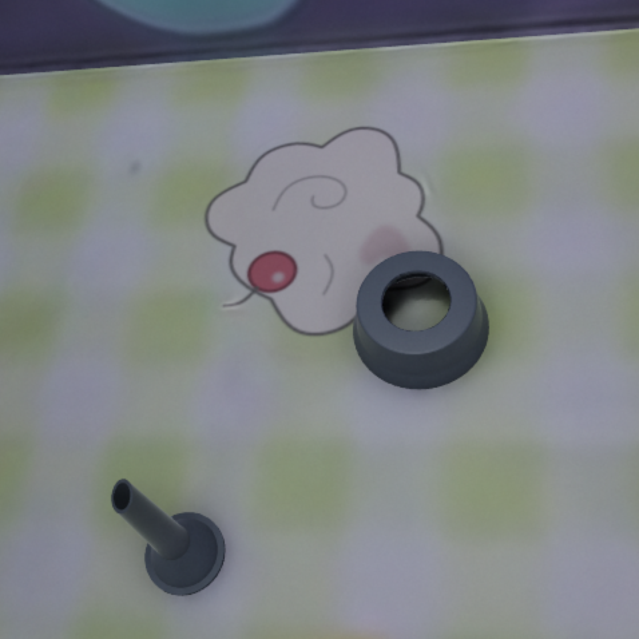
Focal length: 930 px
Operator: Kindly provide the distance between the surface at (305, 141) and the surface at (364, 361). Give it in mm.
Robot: 80 millimeters
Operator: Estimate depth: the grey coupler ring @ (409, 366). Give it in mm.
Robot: 236 millimeters
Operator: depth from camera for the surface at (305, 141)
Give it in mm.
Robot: 289 millimeters
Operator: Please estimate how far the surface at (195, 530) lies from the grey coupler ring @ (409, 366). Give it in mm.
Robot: 66 millimeters
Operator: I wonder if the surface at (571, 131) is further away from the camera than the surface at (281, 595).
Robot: yes
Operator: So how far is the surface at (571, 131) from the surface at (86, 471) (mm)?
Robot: 168 millimeters
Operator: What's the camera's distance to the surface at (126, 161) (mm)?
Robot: 297 millimeters
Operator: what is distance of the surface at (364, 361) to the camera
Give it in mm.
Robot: 247 millimeters
